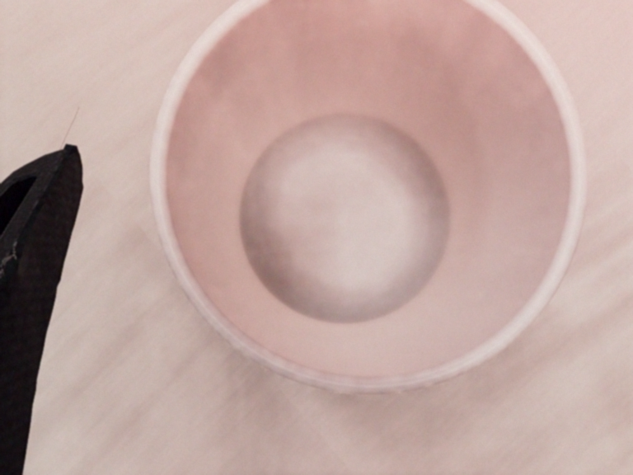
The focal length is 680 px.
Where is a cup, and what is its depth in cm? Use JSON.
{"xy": [431, 119], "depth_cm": 17.8}
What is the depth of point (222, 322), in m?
0.113
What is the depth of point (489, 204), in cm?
16.2
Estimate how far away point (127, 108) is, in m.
0.217
